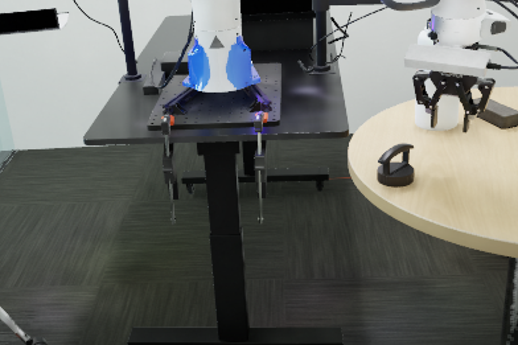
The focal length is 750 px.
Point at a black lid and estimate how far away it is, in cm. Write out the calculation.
Location: (403, 171)
Edges: (395, 145), (395, 187)
Size in pixels = 187 - 145 = 42 px
Physical size ~ 7.7 cm
Distance from the camera = focal length * physical size / size in pixels = 750 * 7.7 / 42 = 137.5 cm
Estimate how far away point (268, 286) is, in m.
2.359
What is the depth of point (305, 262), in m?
2.467
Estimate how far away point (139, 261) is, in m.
2.563
